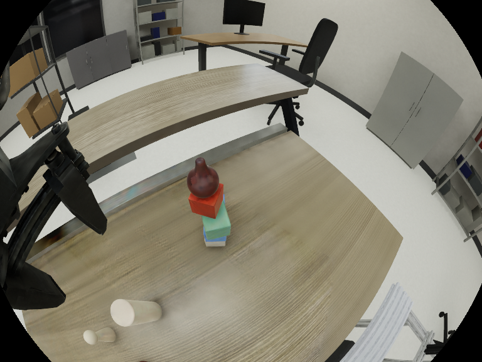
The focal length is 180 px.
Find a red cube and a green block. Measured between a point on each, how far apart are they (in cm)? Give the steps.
Red cube: pixel (200, 203), depth ≈ 17.3 cm
Green block: pixel (219, 227), depth ≈ 18.8 cm
Difference across the image ≈ 3.2 cm
Depth difference = 18.8 − 17.3 = 1.5 cm
Total distance = √(difference across the image² + depth difference²) = √(3.2² + 1.5²) = 3.5 cm
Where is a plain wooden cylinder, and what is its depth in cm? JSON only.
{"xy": [121, 307], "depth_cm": 11.8}
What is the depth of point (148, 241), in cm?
24.9
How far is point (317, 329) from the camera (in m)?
0.18
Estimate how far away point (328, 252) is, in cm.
26.5
